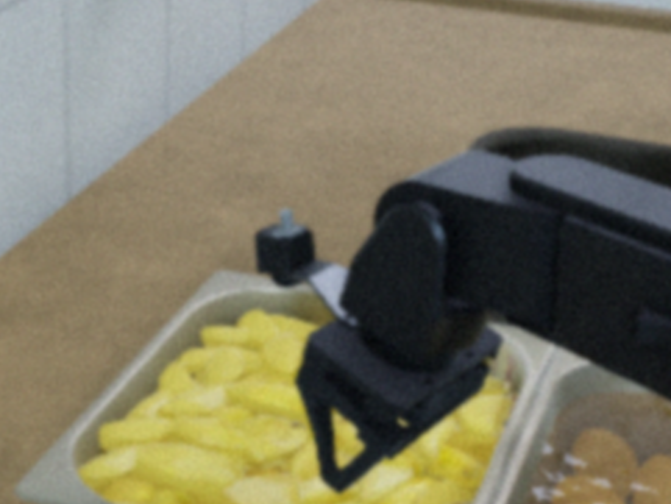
The spot at [109, 154] or the spot at [605, 341]: which one is nearer the camera? The spot at [605, 341]
what is distance of the spot at [79, 98] to the camera
I need it in cm. ~147cm
Tell me the distance from the viewpoint to the spot at [435, 435]. I need it in cm. ~95cm
Which is closer to where the photo was taken from, the spot at [137, 48] or the spot at [221, 368]? The spot at [221, 368]
Estimate the distance between the camera and the spot at [522, 438]. I need it in cm. ~96cm
Q: distance between the spot at [522, 438] and the spot at [435, 435] in cm? ~5cm
